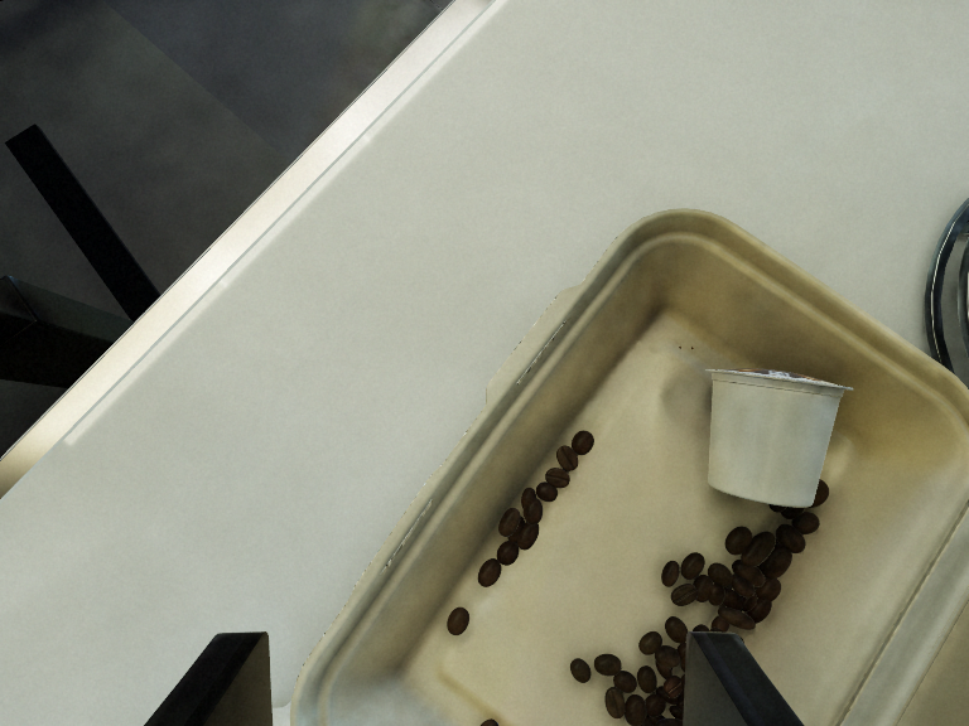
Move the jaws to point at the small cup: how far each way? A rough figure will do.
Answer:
Shift it 10 centimetres right and 2 centimetres up.
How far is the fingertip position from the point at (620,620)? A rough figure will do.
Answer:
roughly 16 centimetres
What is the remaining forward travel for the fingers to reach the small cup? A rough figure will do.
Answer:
That'd be 11 centimetres.
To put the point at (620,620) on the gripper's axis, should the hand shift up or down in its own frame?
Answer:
Shift down.
